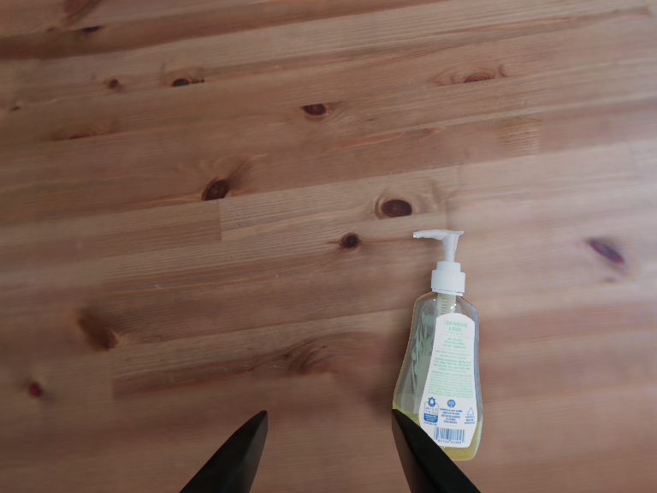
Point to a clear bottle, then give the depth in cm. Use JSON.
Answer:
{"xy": [452, 404], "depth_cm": 17.4}

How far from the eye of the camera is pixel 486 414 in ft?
0.68

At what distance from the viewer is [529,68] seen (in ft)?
0.79

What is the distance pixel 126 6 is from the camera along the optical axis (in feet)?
0.86

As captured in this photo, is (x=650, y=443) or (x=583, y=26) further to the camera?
(x=583, y=26)

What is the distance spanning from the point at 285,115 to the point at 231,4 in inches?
6.23

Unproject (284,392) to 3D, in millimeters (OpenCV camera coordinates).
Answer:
(-43, 143, 213)

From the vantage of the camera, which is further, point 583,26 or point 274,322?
point 583,26

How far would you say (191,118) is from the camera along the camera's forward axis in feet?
0.80

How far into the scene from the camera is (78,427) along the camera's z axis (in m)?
0.21

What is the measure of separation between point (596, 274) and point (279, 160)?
0.35 m

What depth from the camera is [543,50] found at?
244mm

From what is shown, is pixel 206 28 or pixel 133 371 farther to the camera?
pixel 206 28

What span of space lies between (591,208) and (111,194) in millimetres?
510

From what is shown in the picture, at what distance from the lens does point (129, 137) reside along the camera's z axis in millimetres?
244

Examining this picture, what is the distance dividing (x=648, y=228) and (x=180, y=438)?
0.51m

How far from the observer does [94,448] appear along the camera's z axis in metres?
0.21

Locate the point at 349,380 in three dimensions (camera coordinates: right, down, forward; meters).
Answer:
(0.021, 0.131, 0.212)
